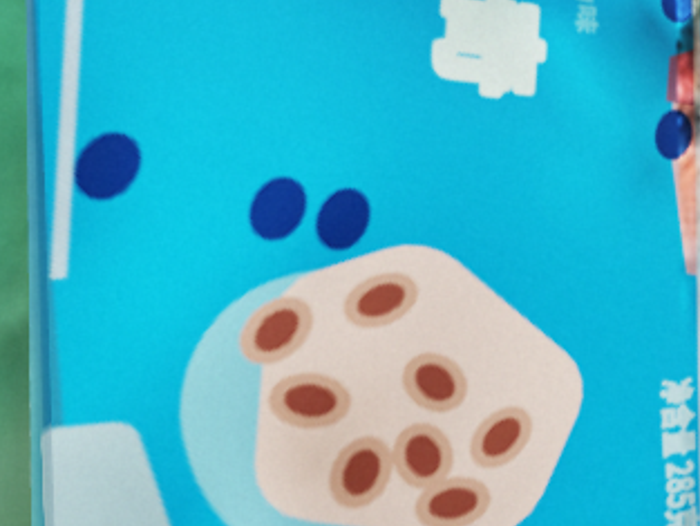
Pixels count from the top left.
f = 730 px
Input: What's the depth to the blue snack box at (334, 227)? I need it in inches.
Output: 5.4 inches.
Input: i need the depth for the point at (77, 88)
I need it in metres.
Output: 0.122 metres.
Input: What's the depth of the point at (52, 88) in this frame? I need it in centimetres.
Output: 12.0 centimetres.
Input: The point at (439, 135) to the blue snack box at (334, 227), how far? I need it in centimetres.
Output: 2.9 centimetres.
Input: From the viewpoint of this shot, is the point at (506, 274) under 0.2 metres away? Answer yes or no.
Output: Yes.
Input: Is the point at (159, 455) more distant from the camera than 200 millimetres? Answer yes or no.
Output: No.
